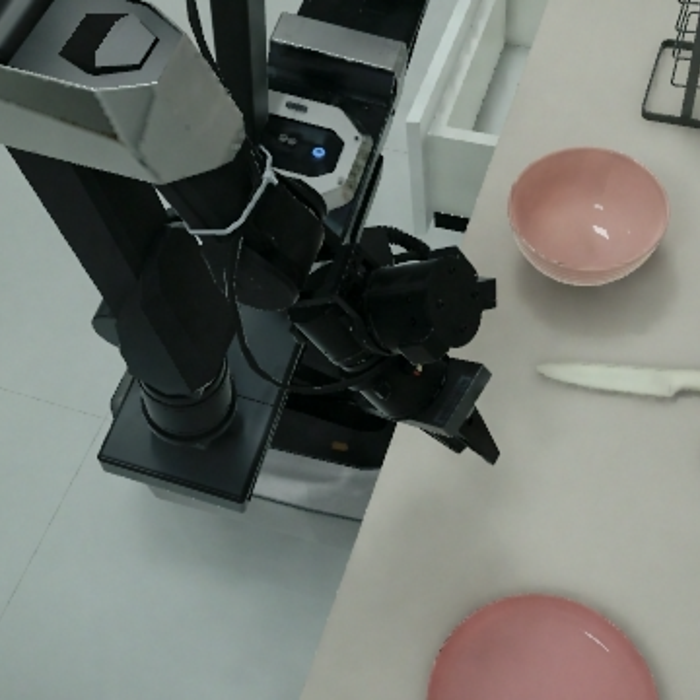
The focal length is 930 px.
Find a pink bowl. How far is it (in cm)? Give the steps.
Pixel: (562, 205)
Opposite edges: (519, 248), (657, 179)
Size in the image = √((657 - 519)² + (248 - 179)²) = 154 px
True size ≈ 15.0 cm
Depth = focal length · true size / size in the image = 930 · 15.0 / 154 = 90.6 cm
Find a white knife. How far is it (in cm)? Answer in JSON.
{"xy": [586, 374], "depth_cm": 84.8}
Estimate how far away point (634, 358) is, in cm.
85.8
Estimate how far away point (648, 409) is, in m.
0.831
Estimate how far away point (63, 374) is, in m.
1.881
